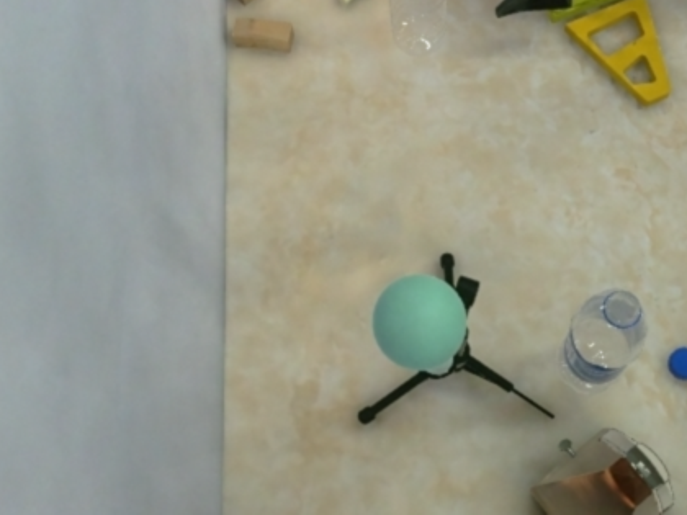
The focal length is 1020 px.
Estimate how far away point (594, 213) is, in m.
1.081
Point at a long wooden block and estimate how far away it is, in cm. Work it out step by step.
Position in the image: (244, 30)
Opposite edges: (234, 32), (294, 38)
Size in the image = √((294 − 234)² + (38 − 32)²) = 60 px
True size ≈ 6.9 cm
Distance from the camera = focal length × true size / size in the image = 1020 × 6.9 / 60 = 117.3 cm
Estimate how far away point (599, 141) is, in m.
1.116
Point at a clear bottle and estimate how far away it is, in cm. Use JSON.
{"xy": [411, 35], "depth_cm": 112.2}
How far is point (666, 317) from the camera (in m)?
1.030
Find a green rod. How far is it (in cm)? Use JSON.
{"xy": [435, 311], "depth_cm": 49.6}
